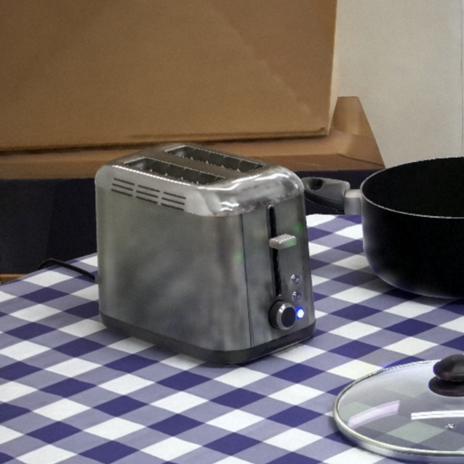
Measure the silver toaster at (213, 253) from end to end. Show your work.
Physical span: about 23.7 cm
Opposite edges: (97, 253), (309, 253)
Span in the image = 309 - 97 = 212 px
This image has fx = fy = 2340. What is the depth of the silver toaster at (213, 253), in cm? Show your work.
Distance = focal length * physical span / span in the image = 2340 * 23.7 / 212 = 261.6 cm
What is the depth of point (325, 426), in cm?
228.5
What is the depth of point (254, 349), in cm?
244.3
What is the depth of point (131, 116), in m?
3.217
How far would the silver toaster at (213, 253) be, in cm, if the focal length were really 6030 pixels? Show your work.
Distance = focal length * physical span / span in the image = 6030 * 23.7 / 212 = 674.1 cm
